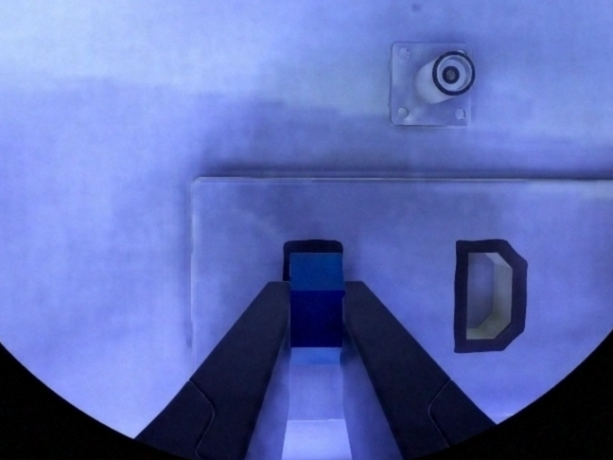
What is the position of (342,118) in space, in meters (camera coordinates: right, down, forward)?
(0.008, -0.024, 0.148)

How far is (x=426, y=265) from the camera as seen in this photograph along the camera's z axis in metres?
0.144

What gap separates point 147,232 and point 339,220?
0.040 metres

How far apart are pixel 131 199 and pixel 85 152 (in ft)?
0.043

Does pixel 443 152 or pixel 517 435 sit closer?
pixel 517 435

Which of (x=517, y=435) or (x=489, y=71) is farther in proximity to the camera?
(x=489, y=71)

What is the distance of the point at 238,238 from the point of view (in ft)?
0.457

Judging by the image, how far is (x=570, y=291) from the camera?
147mm

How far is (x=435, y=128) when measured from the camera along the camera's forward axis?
0.493 ft

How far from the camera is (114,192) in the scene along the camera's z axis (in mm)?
144

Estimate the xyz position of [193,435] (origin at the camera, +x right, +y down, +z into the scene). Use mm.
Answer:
(-13, 24, 81)

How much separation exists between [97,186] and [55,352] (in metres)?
0.036

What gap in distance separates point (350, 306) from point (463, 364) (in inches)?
1.77

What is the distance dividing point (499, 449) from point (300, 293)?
3.94 inches

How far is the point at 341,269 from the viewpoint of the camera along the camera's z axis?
124 millimetres

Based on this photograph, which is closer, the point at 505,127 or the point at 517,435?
the point at 517,435

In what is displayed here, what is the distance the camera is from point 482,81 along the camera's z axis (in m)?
0.151

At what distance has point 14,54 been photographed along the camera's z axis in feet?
0.461

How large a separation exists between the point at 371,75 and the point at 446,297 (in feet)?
0.163

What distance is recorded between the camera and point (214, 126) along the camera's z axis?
0.477 ft

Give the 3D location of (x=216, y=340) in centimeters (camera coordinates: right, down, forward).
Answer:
(-1.8, 2.2, 14.0)
